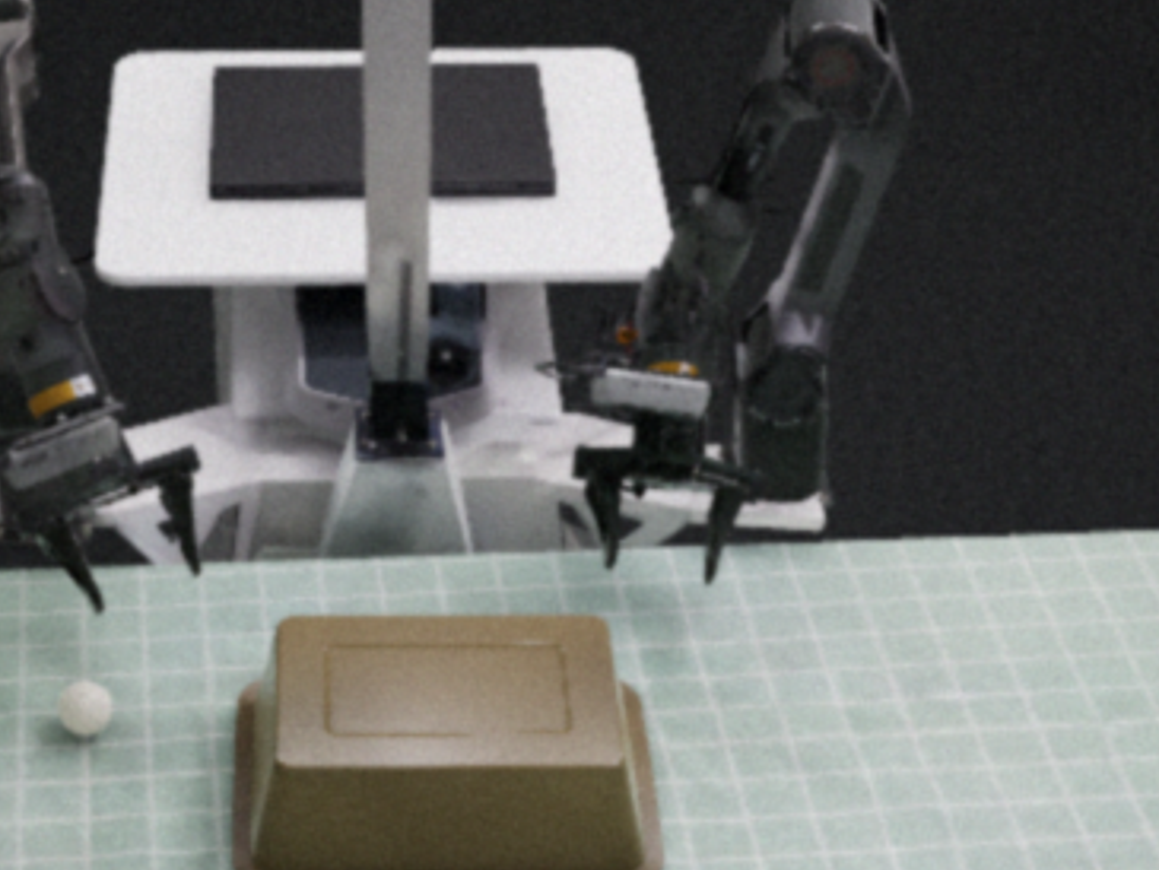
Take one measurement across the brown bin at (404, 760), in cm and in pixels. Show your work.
Physical size ~ 30.8 cm
Edges: (235, 754), (650, 754)
Size in pixels = 650 - 235 = 415 px
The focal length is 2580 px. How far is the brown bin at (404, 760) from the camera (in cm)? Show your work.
Distance = focal length * physical size / size in pixels = 2580 * 30.8 / 415 = 191.5 cm
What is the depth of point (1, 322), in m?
1.922
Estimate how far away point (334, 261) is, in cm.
229.6
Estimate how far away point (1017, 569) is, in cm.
209.3
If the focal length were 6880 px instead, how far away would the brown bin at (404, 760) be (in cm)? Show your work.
Distance = focal length * physical size / size in pixels = 6880 * 30.8 / 415 = 510.6 cm
